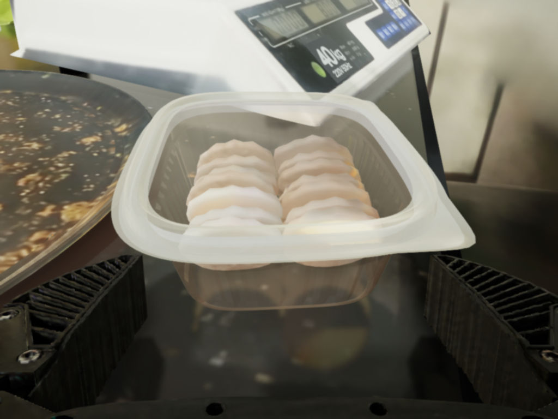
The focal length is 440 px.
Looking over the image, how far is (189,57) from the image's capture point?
0.35 m

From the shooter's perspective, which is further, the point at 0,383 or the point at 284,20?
the point at 284,20

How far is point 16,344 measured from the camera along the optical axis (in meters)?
0.11

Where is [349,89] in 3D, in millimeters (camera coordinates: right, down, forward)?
(58, -99, 367)

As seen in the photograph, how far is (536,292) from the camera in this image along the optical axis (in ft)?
0.44

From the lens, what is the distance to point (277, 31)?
0.34 m

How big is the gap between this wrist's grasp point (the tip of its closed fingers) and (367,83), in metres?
0.26

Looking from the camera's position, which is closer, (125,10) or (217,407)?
(217,407)

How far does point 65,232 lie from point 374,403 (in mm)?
198

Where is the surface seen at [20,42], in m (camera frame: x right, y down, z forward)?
(-0.253, -0.163, 0.436)

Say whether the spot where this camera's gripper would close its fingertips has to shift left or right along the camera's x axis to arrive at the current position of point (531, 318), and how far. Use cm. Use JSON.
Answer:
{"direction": "right", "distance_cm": 6.5}

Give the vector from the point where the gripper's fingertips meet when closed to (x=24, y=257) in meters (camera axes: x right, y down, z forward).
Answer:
(-0.121, 0.000, 0.017)

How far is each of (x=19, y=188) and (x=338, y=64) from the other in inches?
10.19

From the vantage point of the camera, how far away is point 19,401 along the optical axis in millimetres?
88

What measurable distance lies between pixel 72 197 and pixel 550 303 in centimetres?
23.5

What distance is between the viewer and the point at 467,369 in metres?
0.13

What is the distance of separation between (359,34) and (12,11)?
33.2 centimetres

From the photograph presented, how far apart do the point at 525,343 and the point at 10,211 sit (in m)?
0.25

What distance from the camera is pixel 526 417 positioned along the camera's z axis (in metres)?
0.07

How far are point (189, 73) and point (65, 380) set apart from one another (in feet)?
0.95

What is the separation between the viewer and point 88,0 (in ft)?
1.22

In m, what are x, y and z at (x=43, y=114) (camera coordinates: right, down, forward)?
(-0.193, -0.078, 0.365)

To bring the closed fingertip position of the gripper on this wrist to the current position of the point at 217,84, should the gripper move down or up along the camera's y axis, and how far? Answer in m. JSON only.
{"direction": "up", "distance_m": 0.119}

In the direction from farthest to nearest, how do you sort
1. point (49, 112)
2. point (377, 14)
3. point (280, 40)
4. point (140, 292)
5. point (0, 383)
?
point (377, 14) > point (49, 112) > point (280, 40) > point (140, 292) > point (0, 383)

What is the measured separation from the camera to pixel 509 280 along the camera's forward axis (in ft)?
0.46

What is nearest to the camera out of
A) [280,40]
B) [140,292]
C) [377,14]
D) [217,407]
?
[217,407]

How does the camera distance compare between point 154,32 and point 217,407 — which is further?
point 154,32
